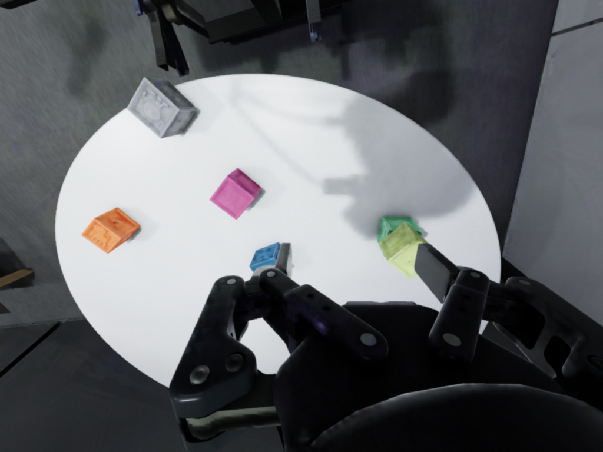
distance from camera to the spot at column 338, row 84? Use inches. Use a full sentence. From the lens, the spot at column 338, row 84 is about 38.1 inches away.
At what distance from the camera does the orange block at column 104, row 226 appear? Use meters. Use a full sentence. The orange block at column 104, row 226 is at a depth of 0.410 meters.
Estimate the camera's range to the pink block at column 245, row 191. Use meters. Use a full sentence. In this image, the depth of the pink block at column 245, row 191 is roughly 0.363 meters.
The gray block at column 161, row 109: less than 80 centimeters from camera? yes
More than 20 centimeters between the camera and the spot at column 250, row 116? yes
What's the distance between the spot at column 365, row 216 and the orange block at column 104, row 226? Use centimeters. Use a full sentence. The spot at column 365, row 216 and the orange block at column 104, row 226 are 46.8 centimeters apart.
